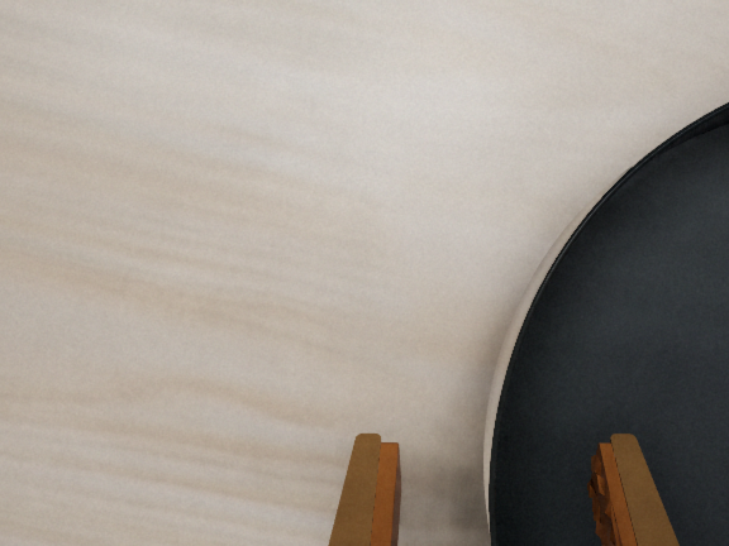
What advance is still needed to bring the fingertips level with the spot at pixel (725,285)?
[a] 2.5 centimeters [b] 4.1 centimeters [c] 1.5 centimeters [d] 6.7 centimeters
[b]
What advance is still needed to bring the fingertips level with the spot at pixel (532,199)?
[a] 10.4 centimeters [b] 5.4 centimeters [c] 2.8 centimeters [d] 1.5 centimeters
[b]
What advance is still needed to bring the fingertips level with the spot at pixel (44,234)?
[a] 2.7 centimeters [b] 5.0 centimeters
[b]
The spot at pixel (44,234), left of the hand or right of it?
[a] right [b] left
[b]
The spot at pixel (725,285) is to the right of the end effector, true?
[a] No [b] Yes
[b]
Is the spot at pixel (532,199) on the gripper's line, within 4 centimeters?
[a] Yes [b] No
[a]
